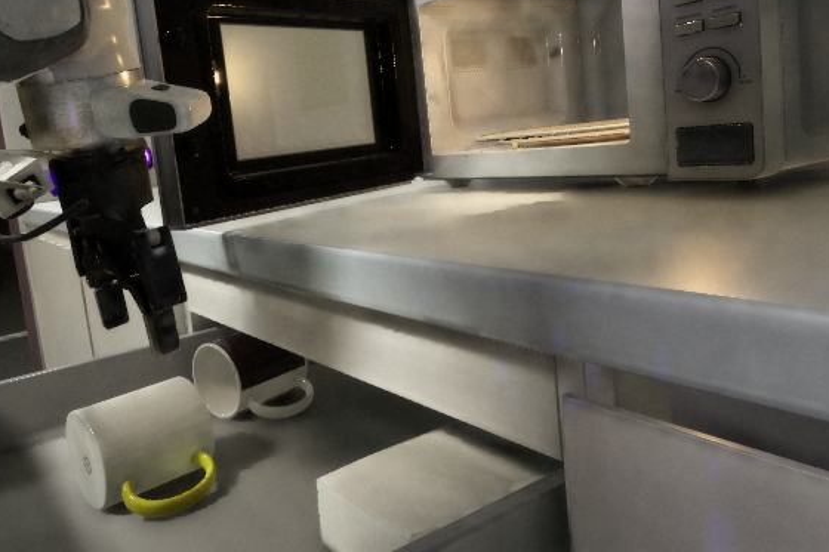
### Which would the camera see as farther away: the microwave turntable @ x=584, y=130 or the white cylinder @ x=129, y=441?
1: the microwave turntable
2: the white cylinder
1: the microwave turntable

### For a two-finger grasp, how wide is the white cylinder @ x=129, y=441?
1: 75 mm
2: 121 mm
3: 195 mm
2: 121 mm

